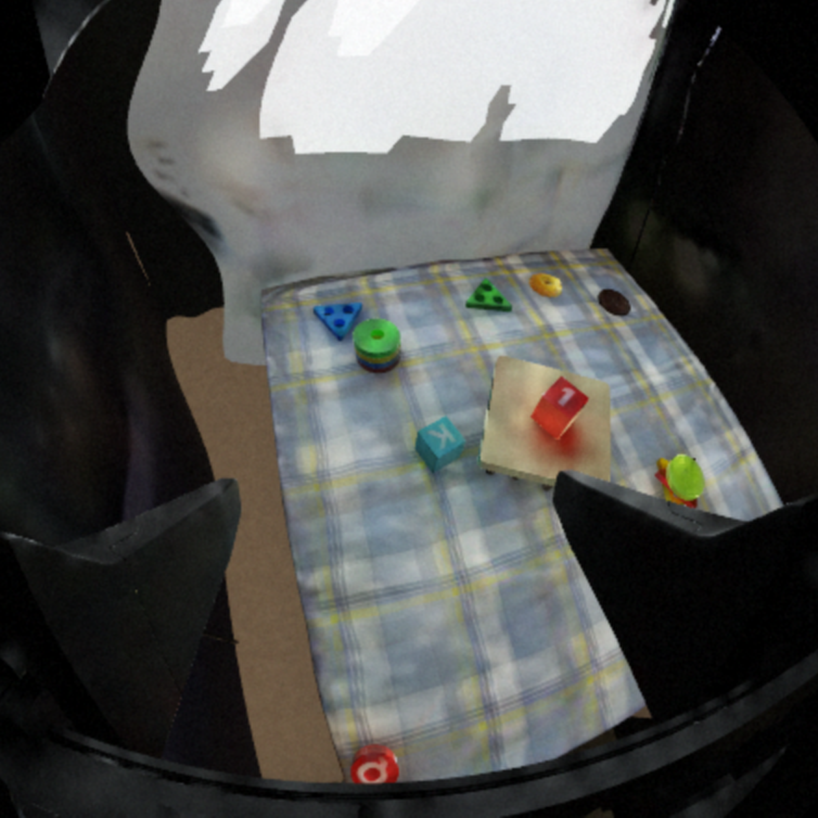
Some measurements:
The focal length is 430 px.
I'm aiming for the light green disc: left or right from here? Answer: Going by the photo, right.
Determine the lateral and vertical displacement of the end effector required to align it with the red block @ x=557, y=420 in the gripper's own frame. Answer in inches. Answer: The alignment correction needed for the red block @ x=557, y=420 in the gripper's own frame is 5.4 inches to the right and 1.8 inches down.
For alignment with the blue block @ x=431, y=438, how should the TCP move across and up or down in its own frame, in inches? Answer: It's 1.8 inches to the right and 2.8 inches down.
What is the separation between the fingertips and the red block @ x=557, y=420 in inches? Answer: About 9.2 inches from the red block @ x=557, y=420.
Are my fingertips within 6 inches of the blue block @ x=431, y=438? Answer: no
